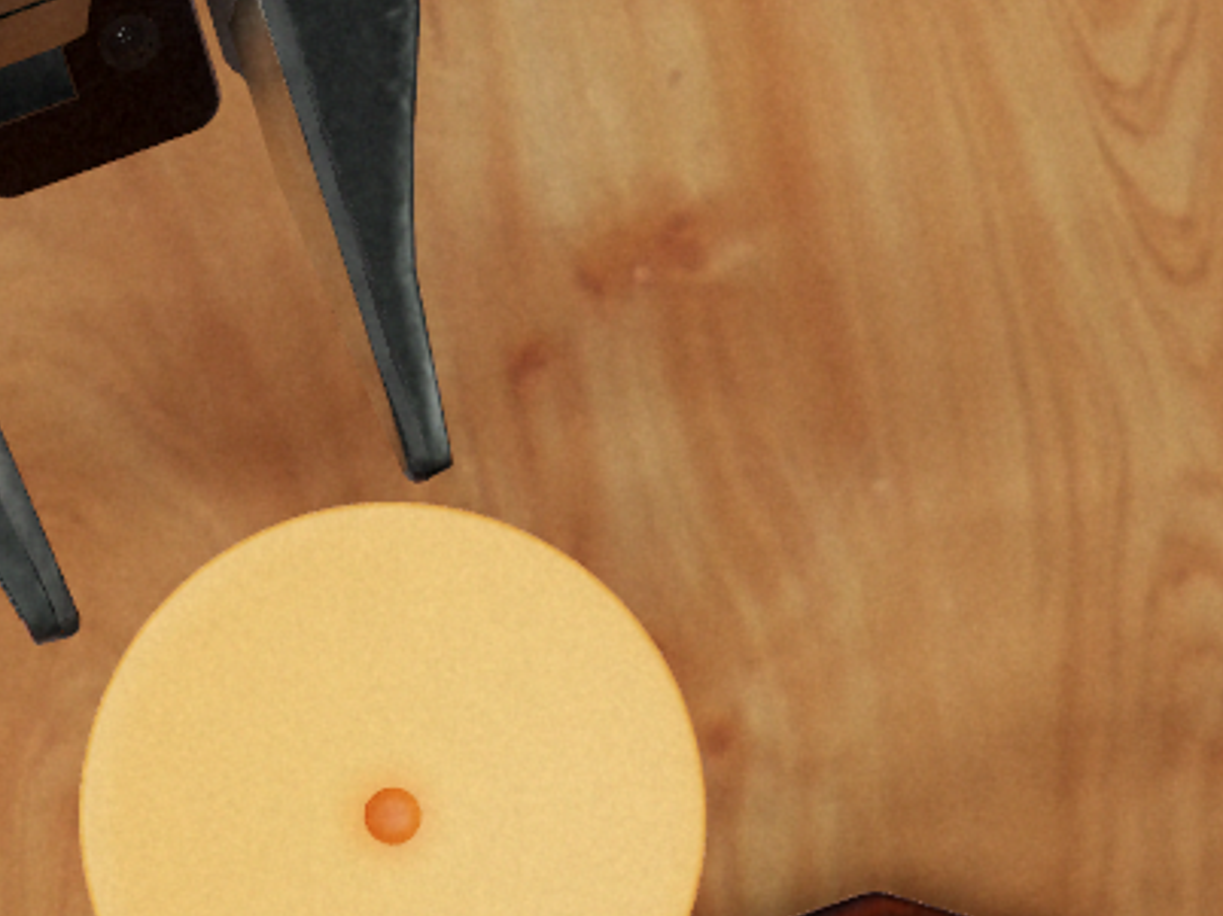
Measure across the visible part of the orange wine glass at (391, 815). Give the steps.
Physical size: about 7.5 cm
Opposite edges: (79, 815), (705, 815)
Size in the image = 705 - 79 = 626 px
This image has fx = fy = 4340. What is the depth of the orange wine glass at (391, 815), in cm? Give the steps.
Distance from the camera = focal length * physical size / size in the image = 4340 * 7.5 / 626 = 52.0 cm
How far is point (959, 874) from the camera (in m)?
0.804
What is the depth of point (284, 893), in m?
0.525
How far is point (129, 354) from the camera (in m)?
0.798
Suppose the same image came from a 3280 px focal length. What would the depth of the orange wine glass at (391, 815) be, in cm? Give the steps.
Distance from the camera = focal length * physical size / size in the image = 3280 * 7.5 / 626 = 39.3 cm
